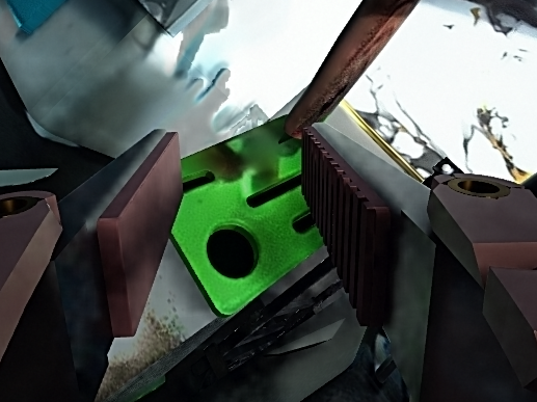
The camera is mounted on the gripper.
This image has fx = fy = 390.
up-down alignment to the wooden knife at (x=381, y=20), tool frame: 4.2 centimetres up.
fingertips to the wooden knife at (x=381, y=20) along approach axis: 7.8 centimetres.
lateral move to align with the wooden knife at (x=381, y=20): 6.4 centimetres right.
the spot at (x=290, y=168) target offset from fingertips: 2.8 centimetres right, 3.4 centimetres down, 10.0 centimetres forward.
